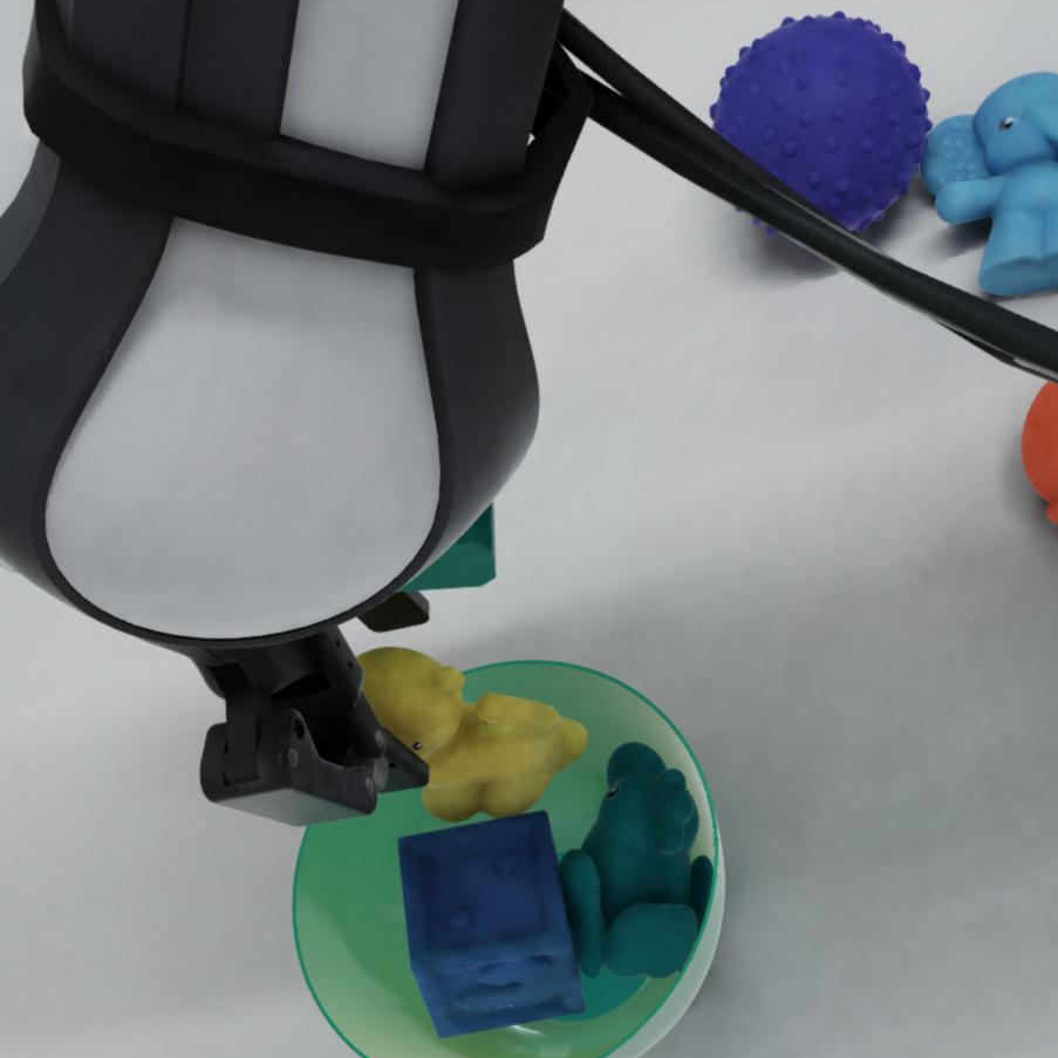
Prompt: Tell me how wide the blue block is.
Options: 5.8 in | 3.5 in | 2.1 in
Response: 2.1 in

Prompt: From where this photo was taken, how far away is the blue block?
Options: 22.8 in | 6.8 in | 3.7 in | 12.4 in
Response: 22.8 in

